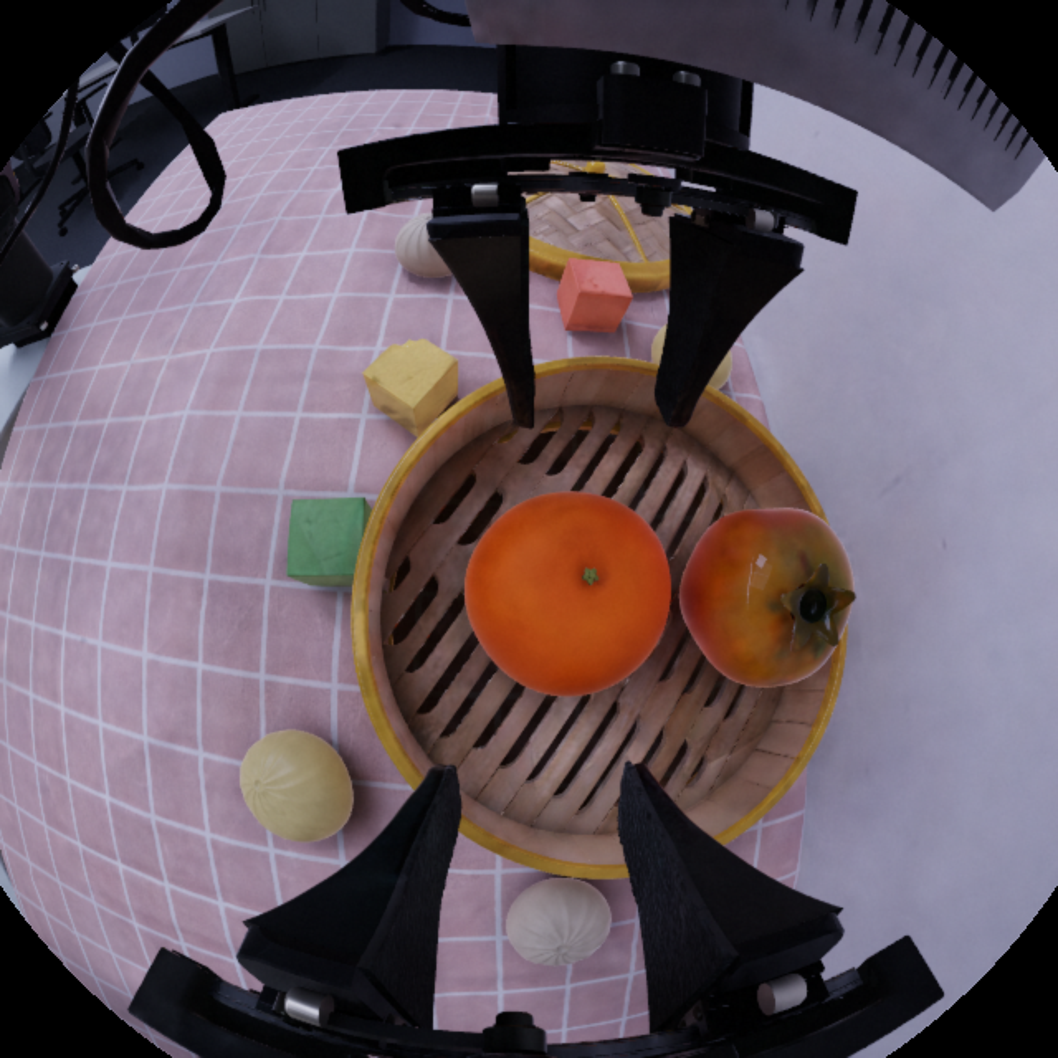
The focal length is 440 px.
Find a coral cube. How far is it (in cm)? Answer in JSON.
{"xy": [592, 283], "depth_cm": 23.5}
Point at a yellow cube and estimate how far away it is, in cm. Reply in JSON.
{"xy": [412, 400], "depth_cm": 19.3}
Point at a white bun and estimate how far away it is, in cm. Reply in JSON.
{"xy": [567, 926], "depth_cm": 13.9}
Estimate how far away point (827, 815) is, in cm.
18.7
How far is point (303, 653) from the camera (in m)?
0.186
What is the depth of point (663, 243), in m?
0.281
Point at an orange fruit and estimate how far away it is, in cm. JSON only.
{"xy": [556, 586], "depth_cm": 13.1}
